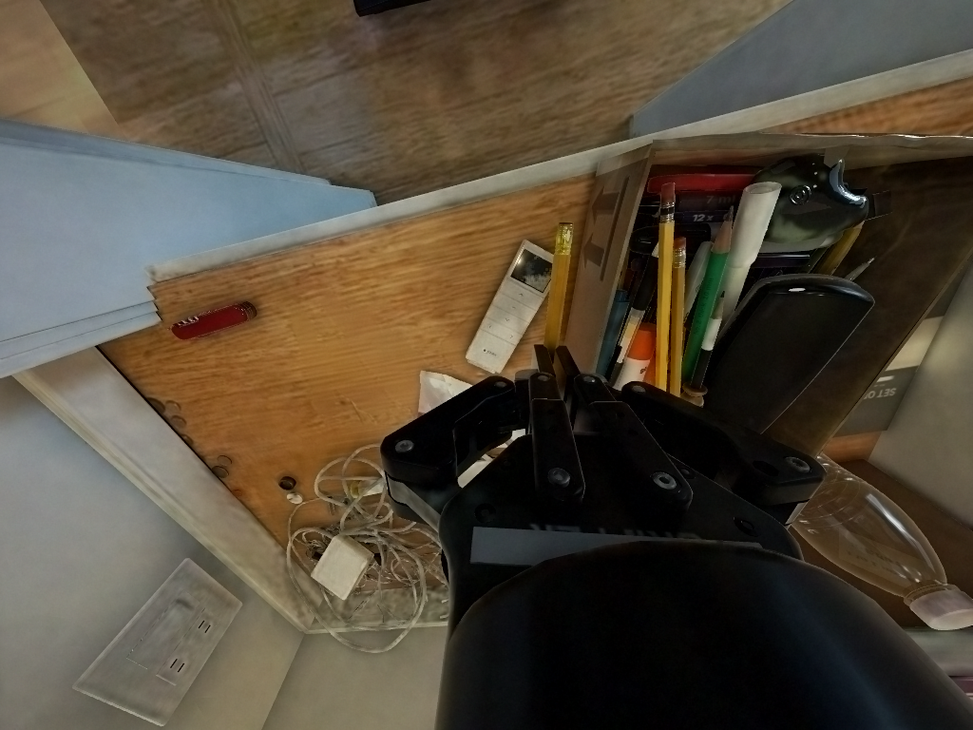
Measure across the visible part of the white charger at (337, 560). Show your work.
Real size: about 7.0 cm
Edges: (324, 552), (362, 575)
Size in pixels = sqrt((362 - 324)^2 + (575 - 552)^2) = 44 px
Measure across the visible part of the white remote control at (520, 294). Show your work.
Real size: about 13.1 cm
Edges: (483, 368), (544, 250)
Size in pixels = sqrt((544 - 483)^2 + (368 - 250)^2) = 133 px
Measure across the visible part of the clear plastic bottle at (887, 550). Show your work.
Real size: about 5.6 cm
Edges: (867, 581), (910, 518)
Size in pixels = sqrt((910 - 867)^2 + (581 - 518)^2) = 76 px
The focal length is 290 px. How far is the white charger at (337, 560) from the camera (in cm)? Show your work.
Depth = focal length * real size / size in pixels = 290 * 7.0 / 44 = 46.1 cm
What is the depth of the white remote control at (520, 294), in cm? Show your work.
Depth = focal length * real size / size in pixels = 290 * 13.1 / 133 = 28.6 cm
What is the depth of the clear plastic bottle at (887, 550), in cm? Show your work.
Depth = focal length * real size / size in pixels = 290 * 5.6 / 76 = 21.4 cm
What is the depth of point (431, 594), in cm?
54.7
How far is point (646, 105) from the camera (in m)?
0.721
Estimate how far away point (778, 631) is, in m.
0.030
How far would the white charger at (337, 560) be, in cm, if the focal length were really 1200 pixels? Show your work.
Depth = focal length * real size / size in pixels = 1200 * 7.0 / 44 = 190.9 cm
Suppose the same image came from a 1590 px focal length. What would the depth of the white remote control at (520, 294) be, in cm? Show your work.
Depth = focal length * real size / size in pixels = 1590 * 13.1 / 133 = 156.6 cm
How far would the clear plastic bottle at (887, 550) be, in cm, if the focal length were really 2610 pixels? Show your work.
Depth = focal length * real size / size in pixels = 2610 * 5.6 / 76 = 192.3 cm
